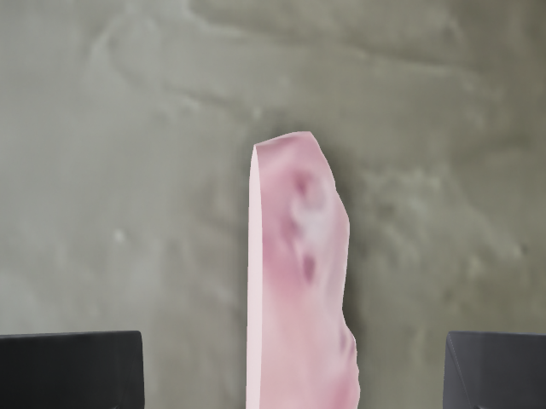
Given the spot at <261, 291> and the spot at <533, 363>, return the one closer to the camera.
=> the spot at <533, 363>
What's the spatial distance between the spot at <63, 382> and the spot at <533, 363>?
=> 4.9 cm
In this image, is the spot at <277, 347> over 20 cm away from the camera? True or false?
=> false
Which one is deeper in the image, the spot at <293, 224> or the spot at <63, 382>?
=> the spot at <293, 224>
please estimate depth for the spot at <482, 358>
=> 8.0 cm
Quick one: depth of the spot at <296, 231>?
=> 14.5 cm
